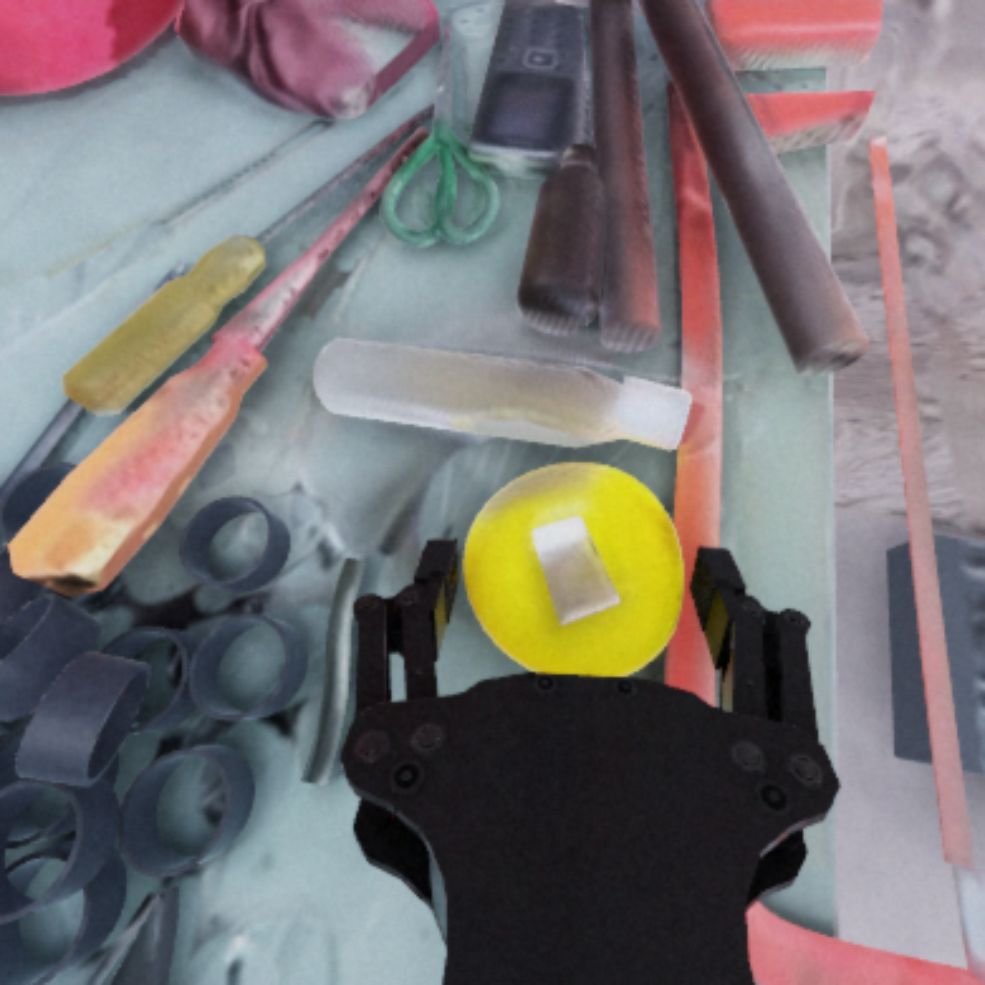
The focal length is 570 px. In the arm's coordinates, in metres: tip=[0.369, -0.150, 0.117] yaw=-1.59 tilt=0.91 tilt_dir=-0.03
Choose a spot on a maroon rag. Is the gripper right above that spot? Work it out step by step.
Maroon rag: pixel (271, 29)
Where the gripper would land: (571, 573)
Gap right in the picture ≈ -0.150 m
Gap up in the picture ≈ 0.248 m
Picture right, in the arm's axes = (cos(yaw), sin(yaw)) = (cos(-1.59), sin(-1.59)) = (-0.019, -1.000)
Picture up, in the arm's axes = (-sin(yaw), cos(yaw)) = (1.000, -0.019)
Move = gap right × picture right + gap up × picture up = -0.150 × (-0.019, -1.000) + 0.248 × (1.000, -0.019) = (0.251, 0.145) m
Target = tip + move = (0.369, -0.150) + (0.251, 0.145) = (0.620, -0.005) m
Length of the move = √(0.251² + 0.145²) = 0.290 m
Lined up (within 0.02 m)? 0.290 ≥ 0.02, so no
